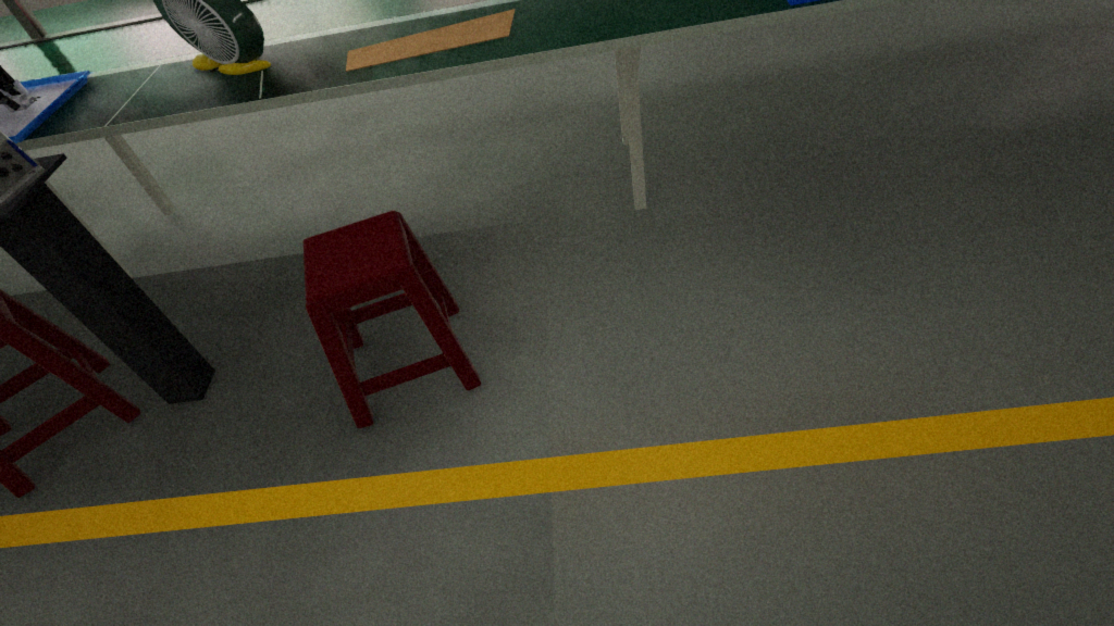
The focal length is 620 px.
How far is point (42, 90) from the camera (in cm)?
178.7
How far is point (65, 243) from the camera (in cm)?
150.7
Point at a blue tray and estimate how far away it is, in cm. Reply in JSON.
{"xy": [59, 101], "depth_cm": 167.6}
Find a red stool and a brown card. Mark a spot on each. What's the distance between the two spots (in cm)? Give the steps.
Red stool: at (360, 278), depth ≈ 148.0 cm
Brown card: at (480, 34), depth ≈ 157.1 cm
Difference in the image plane ≈ 68.0 cm
Depth difference = 157.1 - 148.0 = 9.1 cm
Total distance = sqrt(difference in the image plane^2 + depth difference^2) = sqrt(68.0^2 + 9.1^2) = 68.6 cm
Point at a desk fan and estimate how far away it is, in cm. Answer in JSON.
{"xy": [232, 40], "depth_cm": 159.6}
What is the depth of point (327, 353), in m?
1.558
